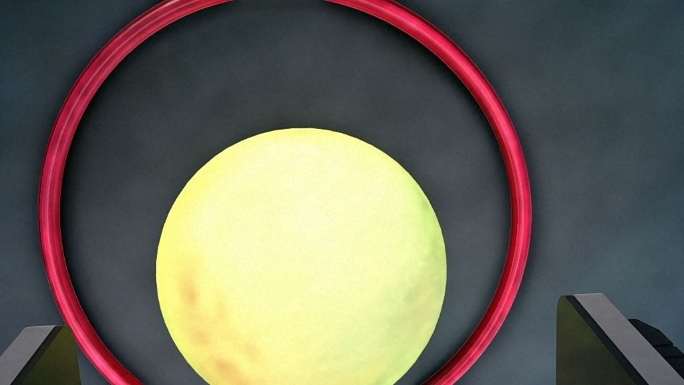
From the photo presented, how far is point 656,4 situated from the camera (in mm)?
213

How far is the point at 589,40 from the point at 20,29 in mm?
146

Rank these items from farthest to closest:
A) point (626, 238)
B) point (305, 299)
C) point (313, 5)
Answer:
point (626, 238)
point (313, 5)
point (305, 299)

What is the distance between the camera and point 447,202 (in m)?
0.223

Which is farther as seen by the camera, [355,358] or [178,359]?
[178,359]

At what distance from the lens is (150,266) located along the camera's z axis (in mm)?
222

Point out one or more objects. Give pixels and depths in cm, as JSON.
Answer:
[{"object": "red ring", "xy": [74, 313], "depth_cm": 21.8}, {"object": "yellow ball", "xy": [296, 212], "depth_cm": 16.0}]

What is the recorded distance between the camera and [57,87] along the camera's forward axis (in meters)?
0.209

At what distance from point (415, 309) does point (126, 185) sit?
9.1cm

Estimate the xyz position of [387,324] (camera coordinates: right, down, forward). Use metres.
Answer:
(0.009, 0.026, 0.163)

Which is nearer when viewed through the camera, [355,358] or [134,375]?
[355,358]

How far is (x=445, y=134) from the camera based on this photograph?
21.8 cm

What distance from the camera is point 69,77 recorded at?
8.22 inches

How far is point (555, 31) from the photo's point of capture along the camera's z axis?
213 mm

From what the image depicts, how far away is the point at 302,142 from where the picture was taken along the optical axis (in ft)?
0.569

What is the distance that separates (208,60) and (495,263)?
0.314 ft

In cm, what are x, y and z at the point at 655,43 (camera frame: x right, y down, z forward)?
(8.3, -4.0, 21.6)

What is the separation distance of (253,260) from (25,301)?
0.315 feet
